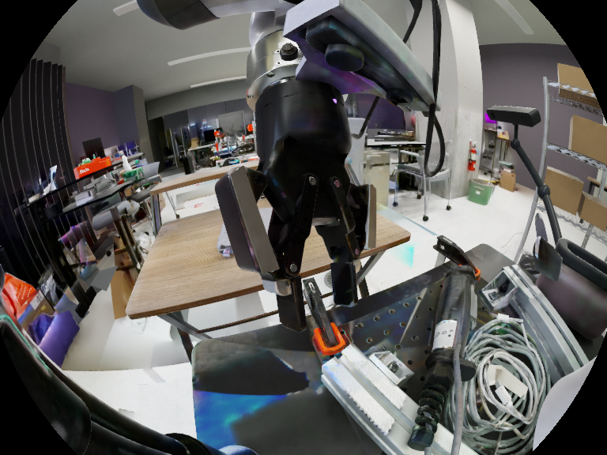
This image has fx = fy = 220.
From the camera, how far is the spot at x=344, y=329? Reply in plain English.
The camera is 0.248 metres from the spot at x=344, y=329.
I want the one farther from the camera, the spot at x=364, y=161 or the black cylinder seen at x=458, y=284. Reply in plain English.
The more distant is the spot at x=364, y=161.
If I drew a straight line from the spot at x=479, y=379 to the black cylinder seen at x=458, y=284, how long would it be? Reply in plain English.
It's about 0.127 metres.
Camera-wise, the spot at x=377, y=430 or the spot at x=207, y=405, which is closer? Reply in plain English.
The spot at x=377, y=430, it seems.
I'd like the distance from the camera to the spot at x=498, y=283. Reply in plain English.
0.241 metres, roughly.
